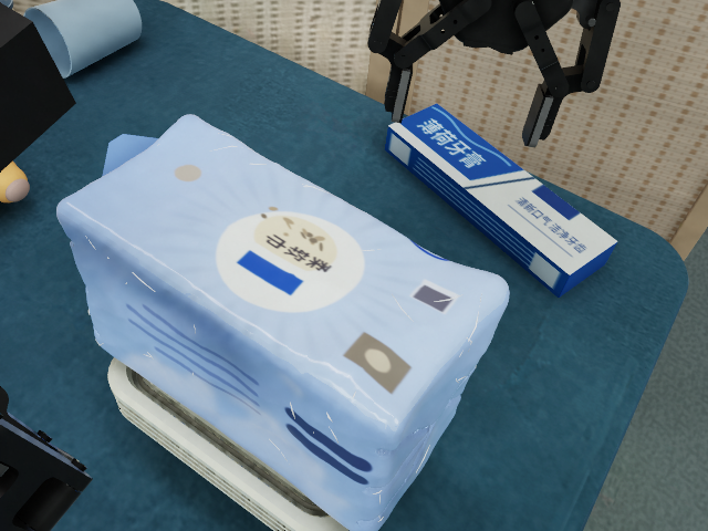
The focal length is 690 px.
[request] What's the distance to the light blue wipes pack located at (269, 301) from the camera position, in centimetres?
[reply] 29.9
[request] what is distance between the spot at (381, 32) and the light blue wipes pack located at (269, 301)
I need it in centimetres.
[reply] 20.9
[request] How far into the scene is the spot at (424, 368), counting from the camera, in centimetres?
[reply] 28.4
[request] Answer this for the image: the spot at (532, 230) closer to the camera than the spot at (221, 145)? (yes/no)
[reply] no
